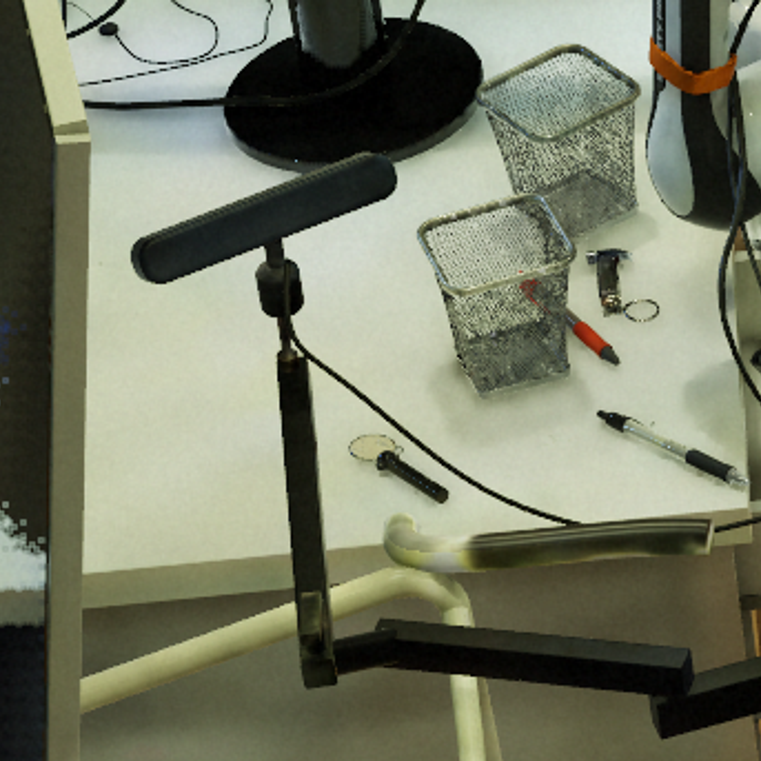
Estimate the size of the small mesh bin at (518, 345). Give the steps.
Real size ≈ 13.6 cm
Edges: (481, 204), (546, 383)
Size in the image = √((546 - 481)² + (383 - 204)²) = 190 px
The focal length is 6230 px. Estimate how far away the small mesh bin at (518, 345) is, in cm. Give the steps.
Distance from the camera = focal length · real size / size in the image = 6230 · 13.6 / 190 = 445.9 cm
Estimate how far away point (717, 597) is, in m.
4.434
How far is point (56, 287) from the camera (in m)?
3.252
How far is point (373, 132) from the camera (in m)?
4.719
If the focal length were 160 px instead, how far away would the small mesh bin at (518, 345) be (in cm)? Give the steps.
Distance from the camera = focal length · real size / size in the image = 160 · 13.6 / 190 = 11.5 cm
